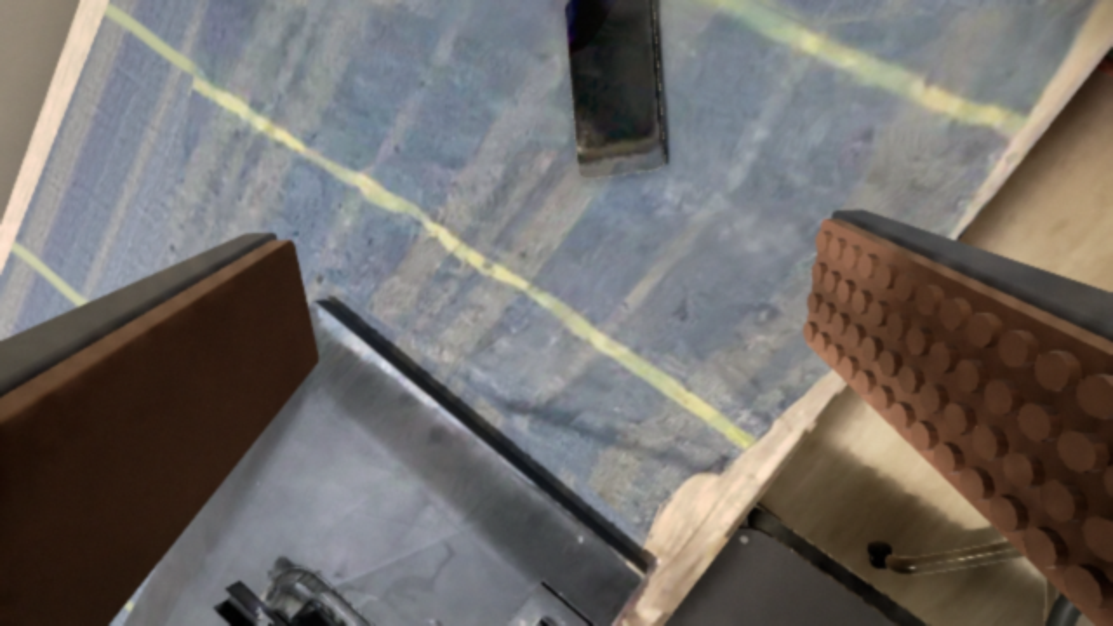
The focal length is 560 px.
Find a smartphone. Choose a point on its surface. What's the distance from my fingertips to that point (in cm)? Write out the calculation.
Where the fingertips would meet: at (556, 265), depth ≈ 9.9 cm
Smartphone: at (611, 98), depth ≈ 49.7 cm
Ahead = object depth − fingertip depth = 49.7 − 9.9 = 39.8 cm
Right of the fingertips ≈ 4.9 cm
Down from the fingertips ≈ -18.2 cm
Total distance = √(ahead² + right² + down²) = √(39.8² + 4.9² + (-18.2)²) = 44.0 cm
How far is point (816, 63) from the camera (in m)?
0.46
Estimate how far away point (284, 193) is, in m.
0.60
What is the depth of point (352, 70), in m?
0.57
